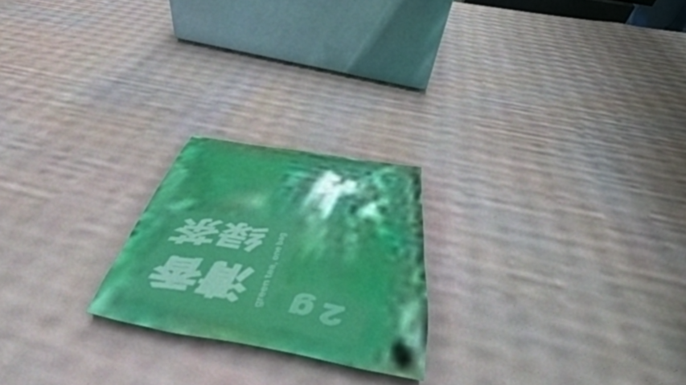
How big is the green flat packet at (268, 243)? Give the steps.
True size ~ 10.0 cm
Edge pixels: (139, 219), (425, 274)
Size in the image = sqrt((425 - 139)**2 + (274 - 219)**2) = 291 px
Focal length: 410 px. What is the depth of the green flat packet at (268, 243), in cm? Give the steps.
Depth = focal length * true size / size in the image = 410 * 10.0 / 291 = 14.1 cm
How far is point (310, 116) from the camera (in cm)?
20.8
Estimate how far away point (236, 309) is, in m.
0.122
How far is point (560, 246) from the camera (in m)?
0.153
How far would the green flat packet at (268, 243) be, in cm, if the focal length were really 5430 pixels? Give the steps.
Depth = focal length * true size / size in the image = 5430 * 10.0 / 291 = 186.6 cm
